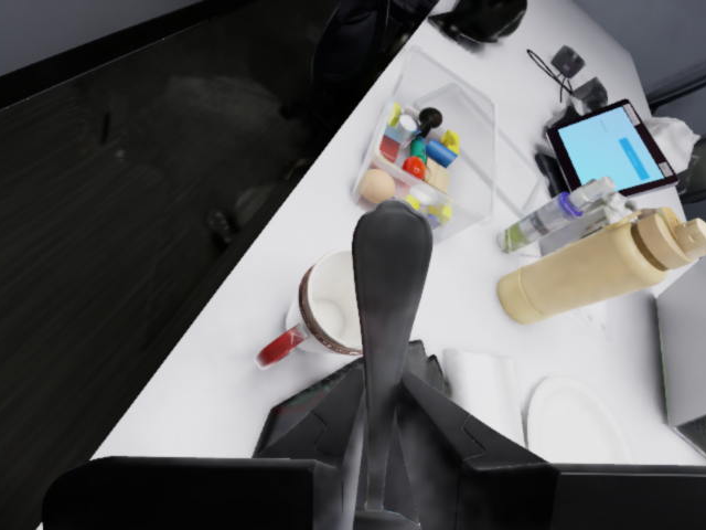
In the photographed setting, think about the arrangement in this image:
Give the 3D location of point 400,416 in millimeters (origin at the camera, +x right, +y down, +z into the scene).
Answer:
(14, 44, 91)

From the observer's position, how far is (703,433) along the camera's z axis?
1.952ft

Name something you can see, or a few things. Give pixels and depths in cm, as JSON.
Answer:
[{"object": "tan water bottle", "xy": [591, 257], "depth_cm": 40.5}, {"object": "dark grey cube", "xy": [564, 64], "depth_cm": 122.4}, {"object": "white mug", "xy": [303, 337], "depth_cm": 27.4}, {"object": "spray bottle", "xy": [560, 208], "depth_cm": 48.9}]

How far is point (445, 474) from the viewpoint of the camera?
0.060 m

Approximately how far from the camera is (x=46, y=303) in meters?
0.896

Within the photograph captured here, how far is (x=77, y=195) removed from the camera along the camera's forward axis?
1045mm

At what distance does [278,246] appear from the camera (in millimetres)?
405

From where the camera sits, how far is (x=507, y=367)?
46.2 centimetres

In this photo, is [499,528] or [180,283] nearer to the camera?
[499,528]

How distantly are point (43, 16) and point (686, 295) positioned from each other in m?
1.937

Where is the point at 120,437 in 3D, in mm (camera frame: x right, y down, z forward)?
(-196, 146, 269)

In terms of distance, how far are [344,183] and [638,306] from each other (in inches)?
29.73

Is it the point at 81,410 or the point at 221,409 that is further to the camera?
the point at 81,410

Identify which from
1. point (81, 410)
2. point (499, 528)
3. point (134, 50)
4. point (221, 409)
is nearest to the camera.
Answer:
point (499, 528)

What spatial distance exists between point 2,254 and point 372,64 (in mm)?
1184

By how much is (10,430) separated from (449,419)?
1.153m

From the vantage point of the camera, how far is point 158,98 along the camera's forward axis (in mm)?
1329

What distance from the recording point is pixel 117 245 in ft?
3.380
